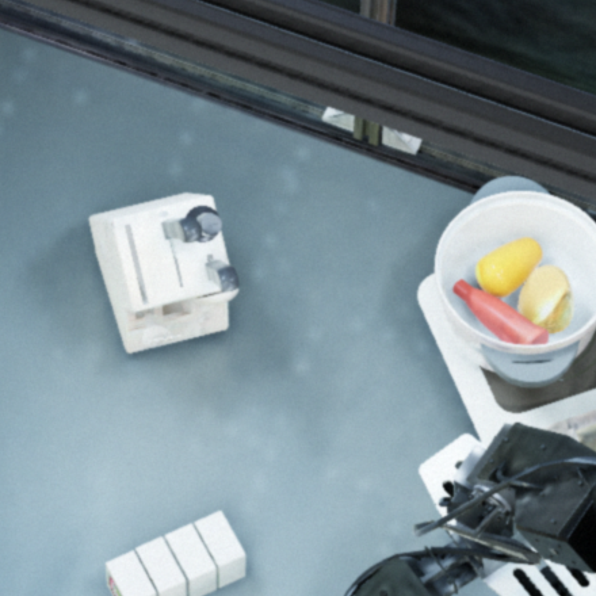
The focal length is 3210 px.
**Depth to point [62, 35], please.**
2.40 meters

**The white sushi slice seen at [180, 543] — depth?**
2.18 meters

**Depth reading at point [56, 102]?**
2.40 meters

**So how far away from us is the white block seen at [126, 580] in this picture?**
2.16 meters

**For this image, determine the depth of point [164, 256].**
2.19 meters

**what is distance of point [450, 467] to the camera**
2.07 meters

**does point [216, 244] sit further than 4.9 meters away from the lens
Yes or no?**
no

